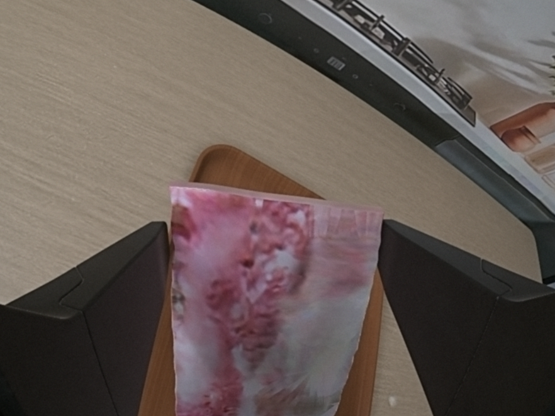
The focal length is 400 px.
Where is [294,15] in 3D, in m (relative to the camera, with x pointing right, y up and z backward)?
(0.026, 0.289, -0.561)

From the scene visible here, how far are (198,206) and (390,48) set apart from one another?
1.827 ft

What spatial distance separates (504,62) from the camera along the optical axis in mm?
500

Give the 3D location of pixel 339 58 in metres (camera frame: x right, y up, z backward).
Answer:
(0.098, 0.238, -0.607)

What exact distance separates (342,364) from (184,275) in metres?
0.06

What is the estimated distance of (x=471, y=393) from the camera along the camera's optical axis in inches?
2.58

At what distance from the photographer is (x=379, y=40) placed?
1.830 feet

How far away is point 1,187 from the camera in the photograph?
29.6 cm

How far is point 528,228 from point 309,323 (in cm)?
105.5

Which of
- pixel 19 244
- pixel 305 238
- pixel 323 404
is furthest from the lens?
pixel 19 244

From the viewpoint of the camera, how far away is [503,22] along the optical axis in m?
0.45

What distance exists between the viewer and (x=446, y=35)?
20.01 inches

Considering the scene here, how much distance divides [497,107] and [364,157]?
0.810 feet

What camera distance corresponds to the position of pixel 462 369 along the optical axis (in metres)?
0.07

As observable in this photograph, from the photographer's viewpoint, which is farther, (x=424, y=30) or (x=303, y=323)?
(x=424, y=30)

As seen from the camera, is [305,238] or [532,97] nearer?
[305,238]

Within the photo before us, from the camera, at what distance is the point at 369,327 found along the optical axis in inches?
18.00
